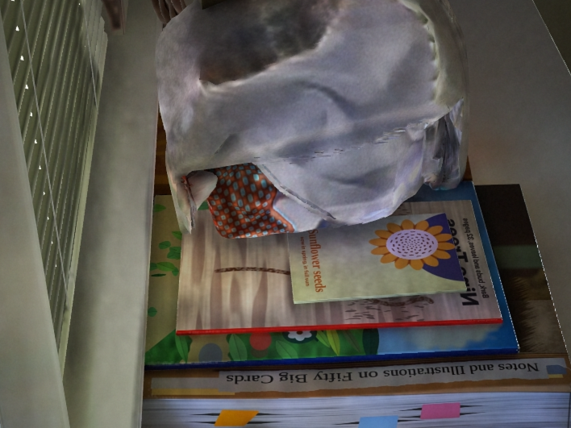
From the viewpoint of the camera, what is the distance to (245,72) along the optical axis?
35.49 inches

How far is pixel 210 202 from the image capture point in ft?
3.103

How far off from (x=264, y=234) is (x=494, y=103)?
1.315 ft

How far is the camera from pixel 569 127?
1229 mm

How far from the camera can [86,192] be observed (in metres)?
1.014

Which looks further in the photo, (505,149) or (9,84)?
(505,149)

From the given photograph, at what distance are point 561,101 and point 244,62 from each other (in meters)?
0.469

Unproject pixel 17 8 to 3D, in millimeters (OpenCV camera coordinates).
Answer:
(-156, -120, 756)

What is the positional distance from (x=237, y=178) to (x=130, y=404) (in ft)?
0.649

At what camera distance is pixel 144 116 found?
1124mm

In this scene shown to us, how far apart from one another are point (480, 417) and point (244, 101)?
0.882ft

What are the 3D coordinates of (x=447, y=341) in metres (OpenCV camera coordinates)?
(0.110, 0.086, 0.884)

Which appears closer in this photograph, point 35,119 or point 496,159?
point 35,119

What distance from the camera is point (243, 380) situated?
0.866m

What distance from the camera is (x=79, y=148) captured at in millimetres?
998

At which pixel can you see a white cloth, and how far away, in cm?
(368, 73), 92.1 cm

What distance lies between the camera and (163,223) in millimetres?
1011

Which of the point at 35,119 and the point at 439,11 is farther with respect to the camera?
the point at 439,11
